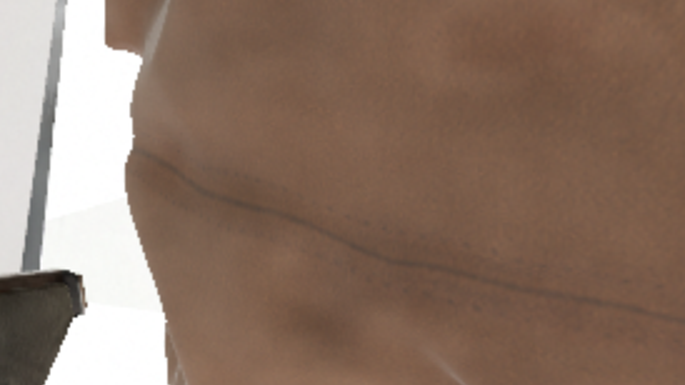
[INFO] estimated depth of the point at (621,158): 6.8 centimetres.
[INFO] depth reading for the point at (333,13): 8.8 centimetres.
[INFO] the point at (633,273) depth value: 7.0 centimetres.
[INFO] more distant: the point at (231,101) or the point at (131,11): The point at (131,11).
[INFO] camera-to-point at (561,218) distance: 7.5 centimetres.
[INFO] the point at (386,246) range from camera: 9.2 centimetres.
